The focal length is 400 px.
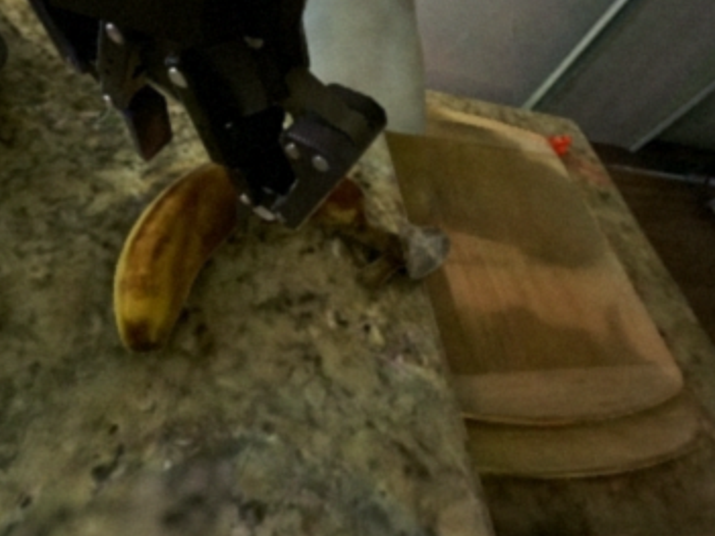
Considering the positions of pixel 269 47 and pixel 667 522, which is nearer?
pixel 269 47

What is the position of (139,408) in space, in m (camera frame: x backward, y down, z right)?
(-0.169, 0.063, -0.099)

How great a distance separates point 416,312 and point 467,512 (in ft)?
0.349

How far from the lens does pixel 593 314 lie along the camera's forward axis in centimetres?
44.5

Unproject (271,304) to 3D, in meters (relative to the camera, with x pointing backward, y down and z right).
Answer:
(-0.220, 0.020, -0.050)

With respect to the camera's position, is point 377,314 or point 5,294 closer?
point 5,294

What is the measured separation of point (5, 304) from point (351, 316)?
173mm

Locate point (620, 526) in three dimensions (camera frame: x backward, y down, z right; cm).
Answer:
(-37.0, 21.7, 21.6)

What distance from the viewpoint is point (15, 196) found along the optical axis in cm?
19.2

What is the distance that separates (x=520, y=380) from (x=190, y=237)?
0.303m

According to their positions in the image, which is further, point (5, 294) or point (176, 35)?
point (5, 294)

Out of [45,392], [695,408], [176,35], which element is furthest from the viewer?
[695,408]

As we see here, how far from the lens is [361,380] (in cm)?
21.9

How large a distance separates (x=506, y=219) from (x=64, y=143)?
42.1 cm

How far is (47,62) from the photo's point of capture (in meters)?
0.243

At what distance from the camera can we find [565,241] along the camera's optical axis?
491mm

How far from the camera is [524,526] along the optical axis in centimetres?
33.6

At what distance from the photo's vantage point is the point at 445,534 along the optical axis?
19.7cm

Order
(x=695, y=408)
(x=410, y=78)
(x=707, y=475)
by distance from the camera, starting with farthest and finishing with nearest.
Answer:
(x=695, y=408) → (x=707, y=475) → (x=410, y=78)

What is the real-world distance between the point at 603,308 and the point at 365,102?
426mm

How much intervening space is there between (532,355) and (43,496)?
14.47 inches

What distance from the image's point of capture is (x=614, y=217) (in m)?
0.619

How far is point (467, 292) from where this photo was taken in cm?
39.4
